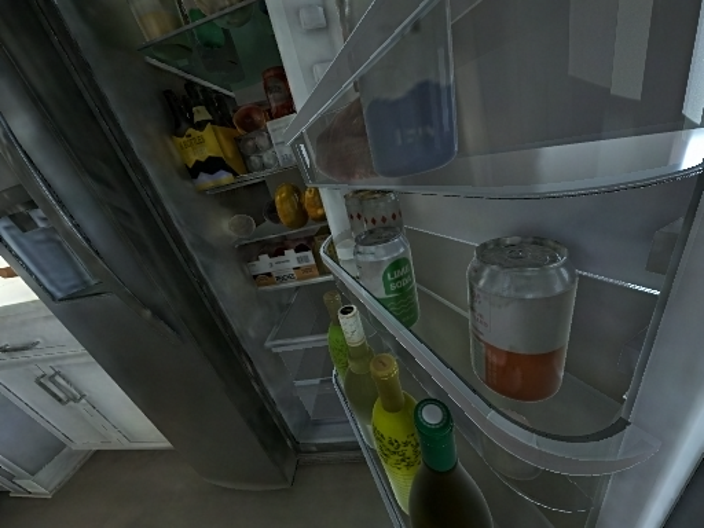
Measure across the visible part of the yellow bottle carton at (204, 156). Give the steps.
True span ~ 14.4 cm
Edges: (184, 162), (237, 147)
Apparent span = sqrt((237 - 184)**2 + (162 - 147)**2) = 55 px
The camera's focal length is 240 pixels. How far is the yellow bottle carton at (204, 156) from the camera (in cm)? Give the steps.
Depth = focal length * true span / apparent span = 240 * 14.4 / 55 = 62.8 cm
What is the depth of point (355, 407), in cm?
37.4
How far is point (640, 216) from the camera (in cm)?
13.9
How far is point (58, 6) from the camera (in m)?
0.436
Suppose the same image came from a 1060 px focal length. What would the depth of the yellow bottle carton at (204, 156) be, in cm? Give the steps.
Depth = focal length * true span / apparent span = 1060 * 14.4 / 55 = 277.5 cm
